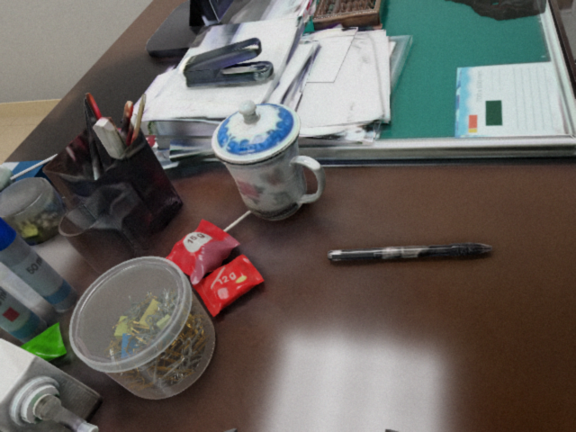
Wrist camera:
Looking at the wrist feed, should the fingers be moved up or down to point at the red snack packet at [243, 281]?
Up
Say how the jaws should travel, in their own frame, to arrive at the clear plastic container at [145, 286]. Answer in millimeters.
127 mm to the left / 65 mm up / 139 mm forward
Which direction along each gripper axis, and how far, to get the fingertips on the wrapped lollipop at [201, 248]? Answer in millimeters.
98 mm to the left / 101 mm up / 215 mm forward
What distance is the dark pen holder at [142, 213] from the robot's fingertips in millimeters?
~331 mm
